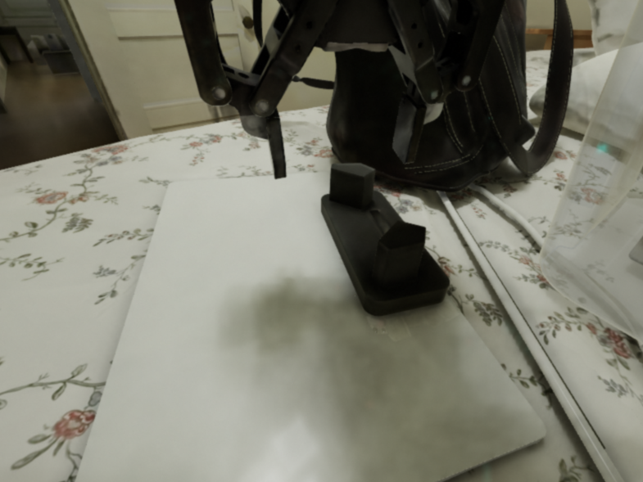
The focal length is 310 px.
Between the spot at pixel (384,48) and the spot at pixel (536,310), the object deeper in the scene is the spot at pixel (536,310).
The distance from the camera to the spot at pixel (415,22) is 12.8cm.
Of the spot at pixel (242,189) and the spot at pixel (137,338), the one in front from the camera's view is the spot at pixel (137,338).
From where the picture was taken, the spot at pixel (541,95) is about 47.9cm away.
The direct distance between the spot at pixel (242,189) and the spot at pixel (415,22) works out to 23.2cm.
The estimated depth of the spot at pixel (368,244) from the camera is 22.9cm.
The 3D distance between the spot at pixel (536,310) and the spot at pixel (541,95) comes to 46.4cm.
